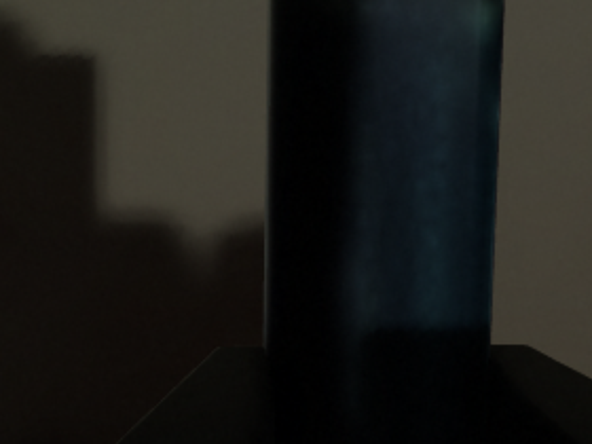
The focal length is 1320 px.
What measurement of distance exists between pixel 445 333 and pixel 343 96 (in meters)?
0.020

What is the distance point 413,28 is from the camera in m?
0.095

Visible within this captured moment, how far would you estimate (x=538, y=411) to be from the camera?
90 mm

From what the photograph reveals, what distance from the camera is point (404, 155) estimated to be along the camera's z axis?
0.319ft

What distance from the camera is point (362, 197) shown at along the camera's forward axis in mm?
98

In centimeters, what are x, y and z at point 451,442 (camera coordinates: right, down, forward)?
(1.2, 1.7, 10.2)

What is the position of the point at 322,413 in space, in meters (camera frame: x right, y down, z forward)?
(0.002, 0.014, 0.101)

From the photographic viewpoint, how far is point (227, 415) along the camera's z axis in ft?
0.290

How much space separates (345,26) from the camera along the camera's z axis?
95 mm

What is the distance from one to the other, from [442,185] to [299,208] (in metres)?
0.011

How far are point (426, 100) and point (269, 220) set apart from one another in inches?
0.58

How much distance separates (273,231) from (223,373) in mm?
11

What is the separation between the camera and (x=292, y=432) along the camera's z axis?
0.333 feet

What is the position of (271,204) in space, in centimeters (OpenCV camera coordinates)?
(-0.2, -0.1, 9.9)

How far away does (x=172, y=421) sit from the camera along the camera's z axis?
0.285 feet

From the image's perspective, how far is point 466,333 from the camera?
0.330ft
